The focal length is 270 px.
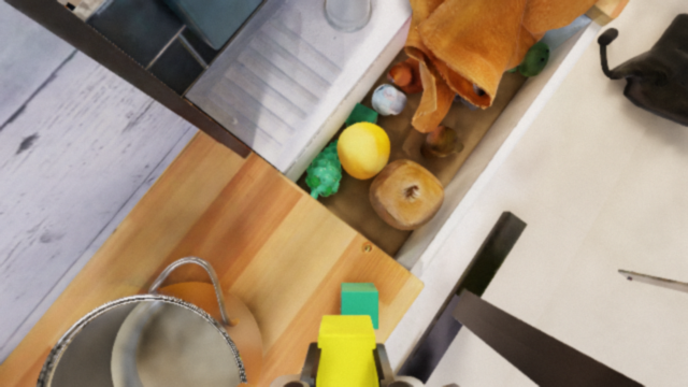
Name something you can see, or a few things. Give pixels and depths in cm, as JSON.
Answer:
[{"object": "green toy", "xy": [324, 178], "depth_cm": 30.6}, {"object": "round yellow toy", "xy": [364, 155], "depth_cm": 29.0}, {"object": "rounded brown toy", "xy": [403, 205], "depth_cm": 28.0}]

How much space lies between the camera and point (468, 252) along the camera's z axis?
2.705ft

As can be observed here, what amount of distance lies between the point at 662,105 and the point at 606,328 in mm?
677

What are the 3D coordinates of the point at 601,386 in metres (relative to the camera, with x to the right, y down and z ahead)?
(0.353, 0.264, 0.376)

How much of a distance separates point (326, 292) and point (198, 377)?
0.127m

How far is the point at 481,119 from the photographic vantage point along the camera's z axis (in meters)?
0.351

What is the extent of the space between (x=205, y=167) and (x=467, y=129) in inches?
12.04

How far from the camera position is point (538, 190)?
0.847m

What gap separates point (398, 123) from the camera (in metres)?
0.355

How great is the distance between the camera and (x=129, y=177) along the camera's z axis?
0.709ft

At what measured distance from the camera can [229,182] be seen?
0.247 meters

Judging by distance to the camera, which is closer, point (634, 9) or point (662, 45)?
point (662, 45)

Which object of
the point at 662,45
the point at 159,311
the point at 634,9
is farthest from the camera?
the point at 634,9

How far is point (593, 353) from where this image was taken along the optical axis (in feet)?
2.664

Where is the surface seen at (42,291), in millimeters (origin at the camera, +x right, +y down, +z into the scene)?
(-237, 77, 215)

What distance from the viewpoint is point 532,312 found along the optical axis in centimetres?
81.6

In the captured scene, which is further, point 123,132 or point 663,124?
point 663,124

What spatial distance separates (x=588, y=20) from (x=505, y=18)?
0.094 metres
